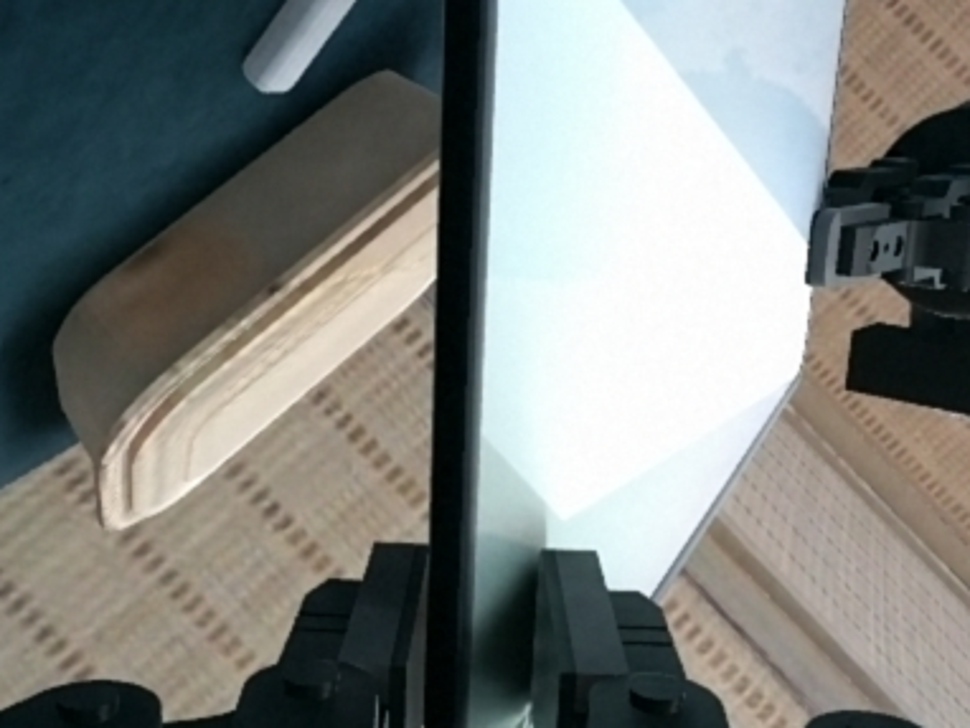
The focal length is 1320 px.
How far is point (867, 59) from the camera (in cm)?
110.0
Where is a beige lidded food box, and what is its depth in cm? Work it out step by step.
Location: (252, 242)
Edges: (61, 404), (413, 81)
Size in pixels = √((413 - 61)² + (404 - 81)²) = 478 px
Actual size ≈ 15.2 cm
Distance = focal length × actual size / size in pixels = 1320 × 15.2 / 478 = 42.0 cm
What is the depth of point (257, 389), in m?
0.42
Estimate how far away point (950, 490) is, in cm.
118.7
